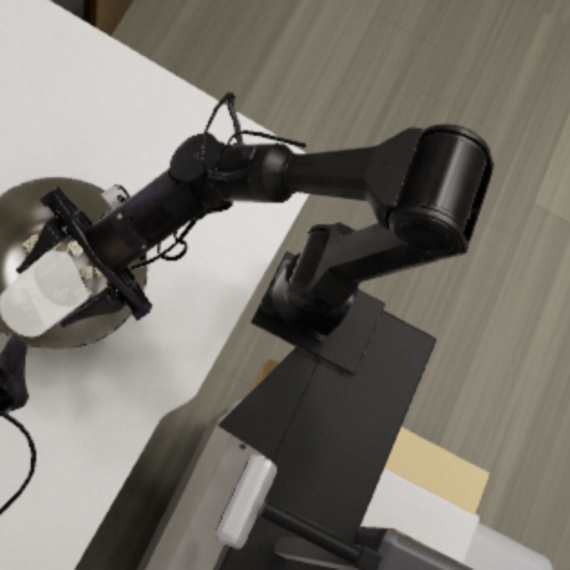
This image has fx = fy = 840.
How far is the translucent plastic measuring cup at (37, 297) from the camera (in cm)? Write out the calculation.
True span ≈ 9.5 cm
Edge pixels: (5, 321), (75, 269)
Span in the image = sqrt((75 - 5)^2 + (321 - 269)^2) = 87 px
Depth = focal length * true span / span in the image = 840 * 9.5 / 87 = 91.7 cm
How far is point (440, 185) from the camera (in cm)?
68.7
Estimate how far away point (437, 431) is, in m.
1.924
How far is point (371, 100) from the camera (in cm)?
211.7
